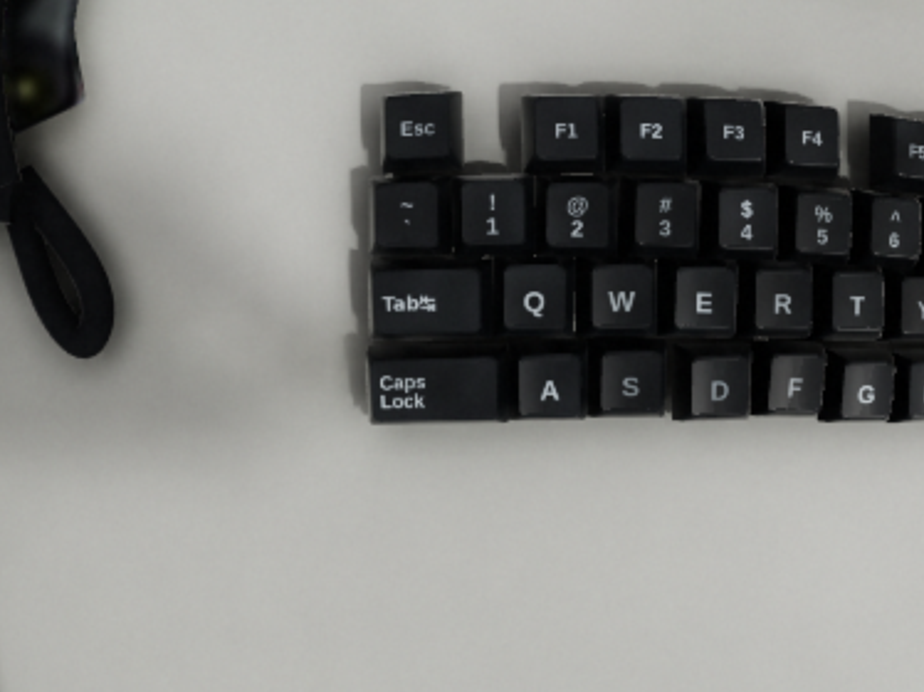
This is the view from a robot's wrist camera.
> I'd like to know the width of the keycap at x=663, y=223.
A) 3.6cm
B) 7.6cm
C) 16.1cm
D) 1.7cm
D) 1.7cm
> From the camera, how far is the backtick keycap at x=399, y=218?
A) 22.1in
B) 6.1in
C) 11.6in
B) 6.1in
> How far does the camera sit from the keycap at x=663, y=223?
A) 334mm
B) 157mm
B) 157mm
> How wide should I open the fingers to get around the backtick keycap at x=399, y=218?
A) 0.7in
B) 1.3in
A) 0.7in
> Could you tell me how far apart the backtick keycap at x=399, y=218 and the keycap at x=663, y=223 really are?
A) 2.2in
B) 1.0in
A) 2.2in
